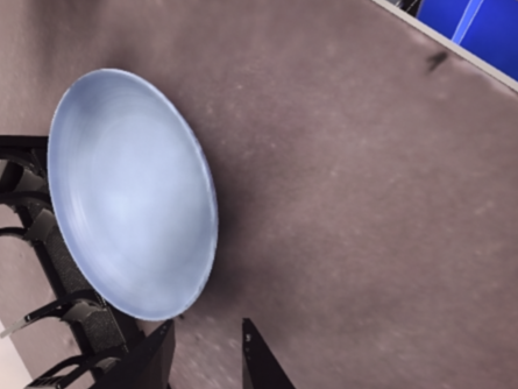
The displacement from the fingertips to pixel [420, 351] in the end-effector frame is 0.11 metres to the right, 0.04 metres down and 0.04 metres forward.
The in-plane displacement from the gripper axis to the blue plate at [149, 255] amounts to 0.07 metres to the left and 0.03 metres down.
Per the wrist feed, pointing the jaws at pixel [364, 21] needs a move up.
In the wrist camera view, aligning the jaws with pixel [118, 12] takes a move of 0.08 metres to the left and 0.17 metres up.
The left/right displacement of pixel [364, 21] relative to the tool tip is 0.07 metres to the right.
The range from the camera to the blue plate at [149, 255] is 0.22 metres.
